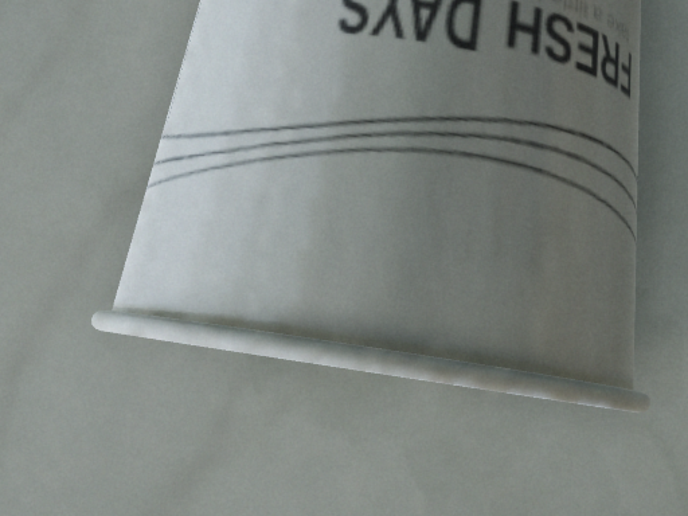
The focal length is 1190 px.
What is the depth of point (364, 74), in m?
0.134
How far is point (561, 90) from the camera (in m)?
0.138
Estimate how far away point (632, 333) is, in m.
0.151
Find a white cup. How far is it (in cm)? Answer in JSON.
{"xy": [312, 163], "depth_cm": 13.3}
